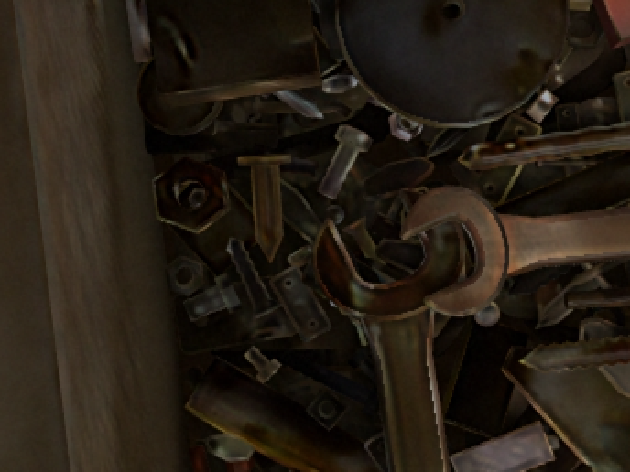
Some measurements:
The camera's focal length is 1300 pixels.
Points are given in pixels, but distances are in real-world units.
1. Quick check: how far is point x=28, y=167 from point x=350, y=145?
9.8 cm
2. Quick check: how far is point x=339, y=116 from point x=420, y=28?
2.8 cm
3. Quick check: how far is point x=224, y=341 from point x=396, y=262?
3.8 cm
